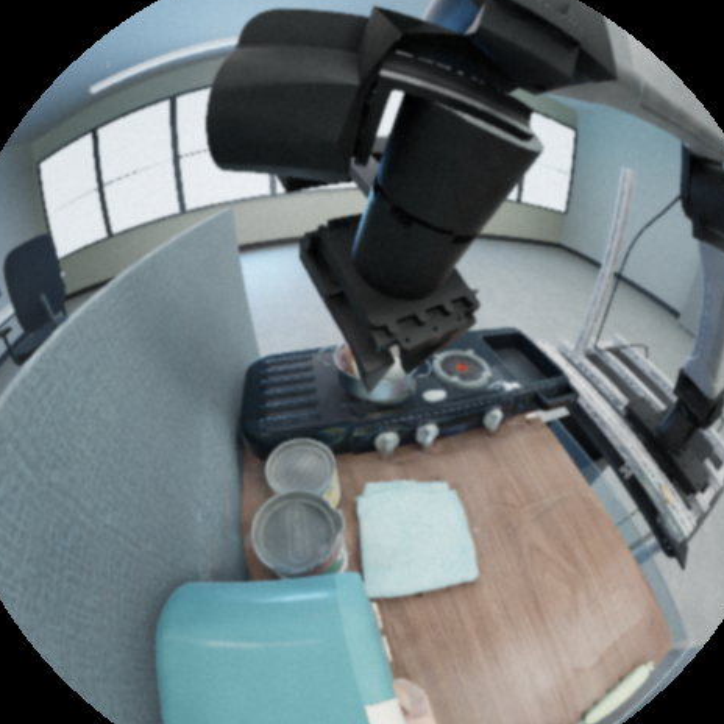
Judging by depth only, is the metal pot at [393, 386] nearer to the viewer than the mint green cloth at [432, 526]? No.
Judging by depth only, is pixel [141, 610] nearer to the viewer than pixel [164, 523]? Yes.
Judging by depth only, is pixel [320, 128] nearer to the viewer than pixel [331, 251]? Yes.
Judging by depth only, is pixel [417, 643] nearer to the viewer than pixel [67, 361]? No.
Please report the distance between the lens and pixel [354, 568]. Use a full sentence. The range from the camera to pixel [354, 568] is 224 millimetres.
